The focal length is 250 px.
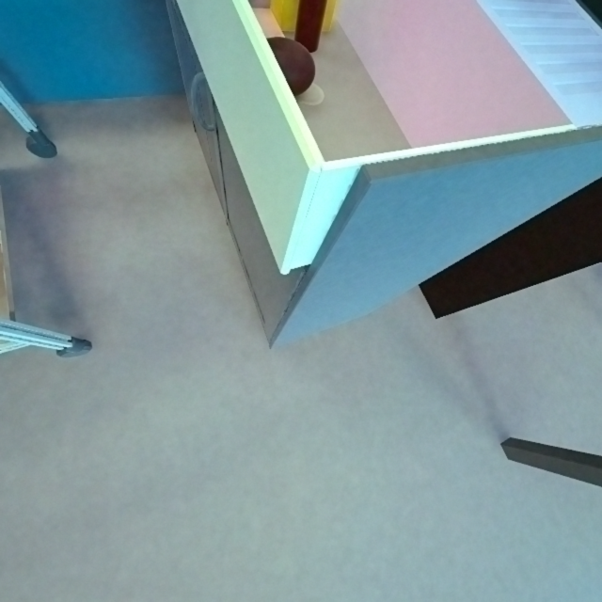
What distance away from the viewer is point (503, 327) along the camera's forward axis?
0.76 m

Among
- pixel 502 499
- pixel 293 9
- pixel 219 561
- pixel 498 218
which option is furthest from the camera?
pixel 502 499

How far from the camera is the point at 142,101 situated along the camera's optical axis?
2.480 ft

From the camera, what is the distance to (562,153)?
0.478ft

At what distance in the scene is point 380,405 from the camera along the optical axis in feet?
2.02

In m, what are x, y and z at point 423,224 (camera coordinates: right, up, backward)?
(0.083, 0.052, -0.172)

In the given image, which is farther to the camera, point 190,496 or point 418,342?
point 418,342

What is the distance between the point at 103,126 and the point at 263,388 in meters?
0.83

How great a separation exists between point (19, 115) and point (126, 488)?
80.8cm

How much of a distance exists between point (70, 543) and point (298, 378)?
0.49m

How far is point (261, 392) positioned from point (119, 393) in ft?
0.95

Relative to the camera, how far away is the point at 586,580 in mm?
582

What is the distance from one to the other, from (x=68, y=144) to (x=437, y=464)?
123.2 centimetres

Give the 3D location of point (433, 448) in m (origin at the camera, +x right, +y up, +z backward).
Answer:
(0.317, -0.353, -0.608)

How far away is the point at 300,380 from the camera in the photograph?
59.7 cm

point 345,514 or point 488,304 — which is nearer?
point 345,514

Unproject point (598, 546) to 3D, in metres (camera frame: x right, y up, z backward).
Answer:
(0.718, -0.591, -0.612)

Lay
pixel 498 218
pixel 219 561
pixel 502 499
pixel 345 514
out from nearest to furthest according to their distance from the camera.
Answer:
pixel 498 218 < pixel 219 561 < pixel 345 514 < pixel 502 499

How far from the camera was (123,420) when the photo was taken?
1.666 feet

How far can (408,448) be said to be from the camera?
59.7 cm

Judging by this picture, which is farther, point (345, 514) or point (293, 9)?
point (345, 514)

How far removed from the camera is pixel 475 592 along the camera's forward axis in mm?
534

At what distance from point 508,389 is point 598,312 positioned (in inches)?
19.60
